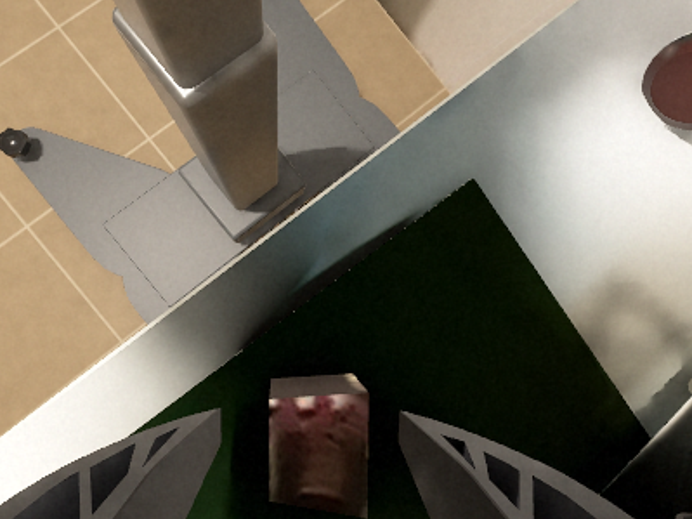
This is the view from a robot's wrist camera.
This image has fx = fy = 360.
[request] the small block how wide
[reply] approx. 2.9 cm
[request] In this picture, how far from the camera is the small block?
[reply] approx. 10.7 cm
